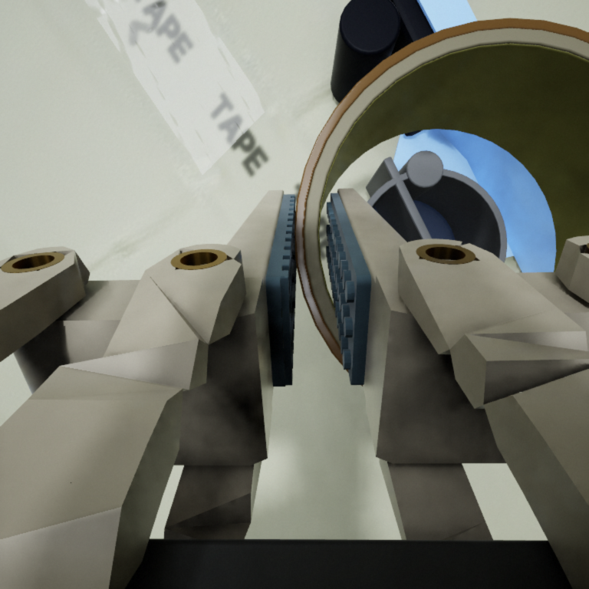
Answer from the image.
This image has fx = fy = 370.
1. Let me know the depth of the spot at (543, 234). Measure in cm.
17.7 cm
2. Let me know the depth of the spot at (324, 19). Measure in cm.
20.9 cm
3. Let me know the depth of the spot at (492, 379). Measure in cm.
2.4 cm
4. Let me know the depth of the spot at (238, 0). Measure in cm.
20.9 cm
